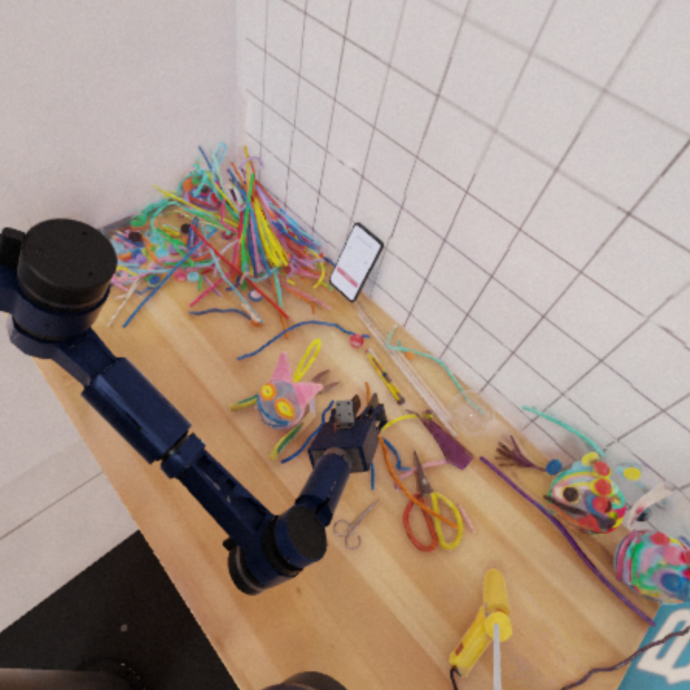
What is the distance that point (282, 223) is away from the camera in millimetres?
1038

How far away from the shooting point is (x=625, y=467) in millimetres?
754

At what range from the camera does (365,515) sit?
29.72 inches

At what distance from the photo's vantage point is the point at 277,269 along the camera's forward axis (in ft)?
3.328

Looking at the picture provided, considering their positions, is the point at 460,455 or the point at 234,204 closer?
the point at 460,455

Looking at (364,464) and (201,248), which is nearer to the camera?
(364,464)

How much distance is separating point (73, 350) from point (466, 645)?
2.038 ft

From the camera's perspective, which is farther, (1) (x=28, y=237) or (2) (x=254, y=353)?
(2) (x=254, y=353)

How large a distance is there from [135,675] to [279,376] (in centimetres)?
63.4

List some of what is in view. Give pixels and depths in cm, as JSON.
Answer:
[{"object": "colourful ball ornament", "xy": [604, 503], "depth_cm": 72.5}, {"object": "yellow hot glue gun", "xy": [486, 627], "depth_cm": 63.1}, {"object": "phone", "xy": [348, 262], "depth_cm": 96.6}]

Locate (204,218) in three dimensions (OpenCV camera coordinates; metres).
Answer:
(-0.316, -0.284, 1.027)

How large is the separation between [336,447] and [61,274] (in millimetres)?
401

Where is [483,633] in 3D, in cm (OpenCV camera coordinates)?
(18.3, 38.3, 64.6)

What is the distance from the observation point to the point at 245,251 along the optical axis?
1.026m

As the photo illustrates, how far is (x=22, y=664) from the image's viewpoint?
86.7 centimetres

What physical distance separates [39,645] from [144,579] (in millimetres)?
202

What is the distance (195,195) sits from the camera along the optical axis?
992 millimetres

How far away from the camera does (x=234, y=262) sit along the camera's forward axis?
0.989 meters
